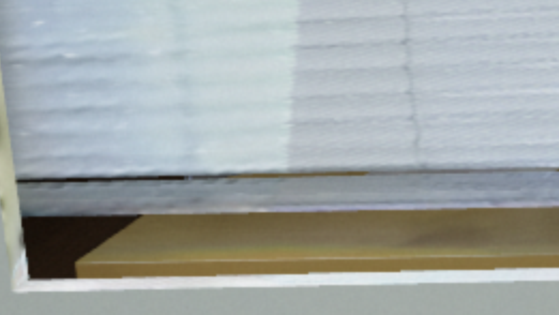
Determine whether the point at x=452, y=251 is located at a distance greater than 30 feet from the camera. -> No
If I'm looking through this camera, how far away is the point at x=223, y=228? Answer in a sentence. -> Measured from the camera, the point at x=223, y=228 is 11.1 feet away.
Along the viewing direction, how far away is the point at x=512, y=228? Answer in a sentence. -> The point at x=512, y=228 has a depth from the camera of 10.7 feet.
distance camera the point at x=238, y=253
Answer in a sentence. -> The z-distance from the camera to the point at x=238, y=253 is 10.7 feet.
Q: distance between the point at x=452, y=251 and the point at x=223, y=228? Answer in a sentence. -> Measured in 3D, the distance from the point at x=452, y=251 to the point at x=223, y=228 is 0.9 feet.
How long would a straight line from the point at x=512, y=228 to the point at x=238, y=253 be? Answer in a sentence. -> The segment joining the point at x=512, y=228 and the point at x=238, y=253 has a length of 0.8 feet.
